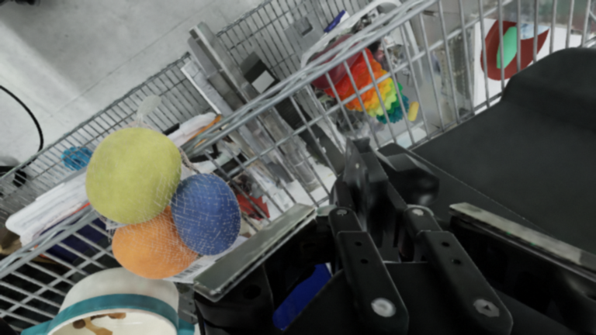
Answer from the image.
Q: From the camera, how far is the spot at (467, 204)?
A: 0.121 meters
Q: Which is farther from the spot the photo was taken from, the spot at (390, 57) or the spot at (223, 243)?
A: The spot at (390, 57)
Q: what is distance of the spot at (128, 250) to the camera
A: 0.242 meters
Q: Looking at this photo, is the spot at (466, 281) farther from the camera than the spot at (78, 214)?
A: No
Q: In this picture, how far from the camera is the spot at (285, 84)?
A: 0.277 meters
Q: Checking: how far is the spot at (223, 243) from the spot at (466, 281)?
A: 0.221 meters
